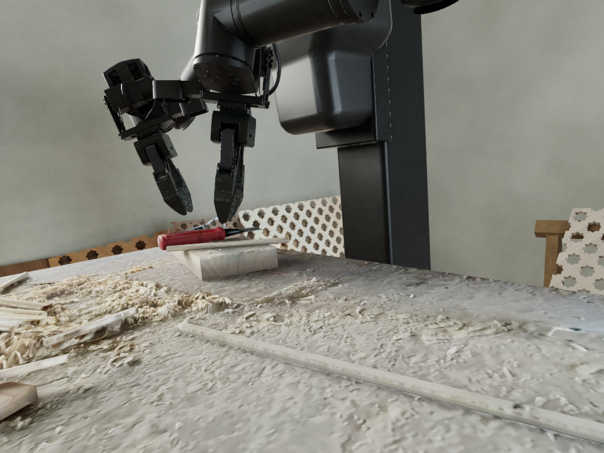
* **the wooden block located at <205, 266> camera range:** 0.591 m
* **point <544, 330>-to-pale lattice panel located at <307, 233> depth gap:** 1.861 m
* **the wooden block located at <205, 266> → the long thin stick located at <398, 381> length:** 0.387 m
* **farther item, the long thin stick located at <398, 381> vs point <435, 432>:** The long thin stick located at <398, 381>
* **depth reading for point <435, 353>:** 0.313 m
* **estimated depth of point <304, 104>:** 0.810 m
